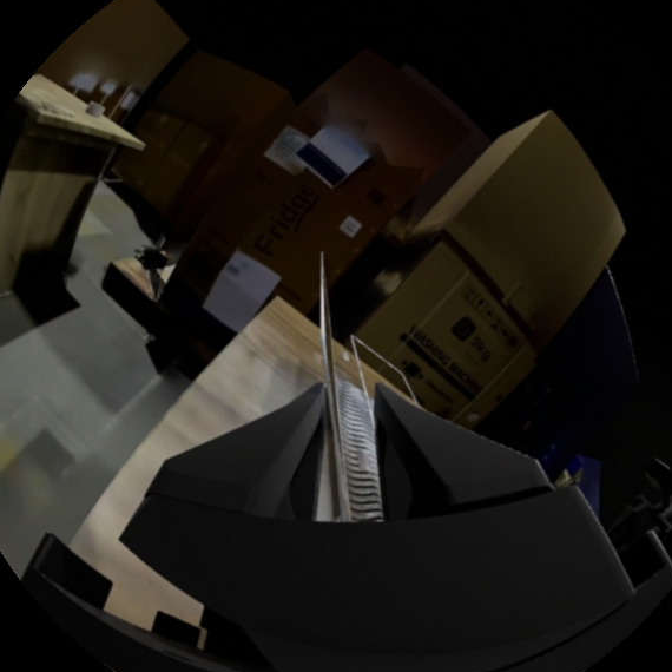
I'd like the distance from the camera to the surface at (x=298, y=173).
A) 92.3 cm
B) 174.8 cm
A)

How far does the camera sit from the surface at (x=449, y=341)?
A) 114.1 cm
B) 167.7 cm
A)

Which one is closer to the lens, the brown carton at (x=379, y=146) or the surface at (x=157, y=320), in this image?
A) the surface at (x=157, y=320)
B) the brown carton at (x=379, y=146)
B)

Distance of the surface at (x=348, y=165) from the lens?
A) 90.8 cm
B) 198.2 cm
A)

The brown carton at (x=379, y=146) from the surface at (x=224, y=292), distance?
A) 127.7 cm
B) 82.3 cm
B)

Distance of the surface at (x=305, y=206) from the lens?
A) 194.3 cm
B) 391.4 cm
C) 96.5 cm
C)

How far from the camera would you say the surface at (x=224, y=292) is?
A) 68.3 cm
B) 166.3 cm
C) 106.6 cm
D) 259.5 cm
C)

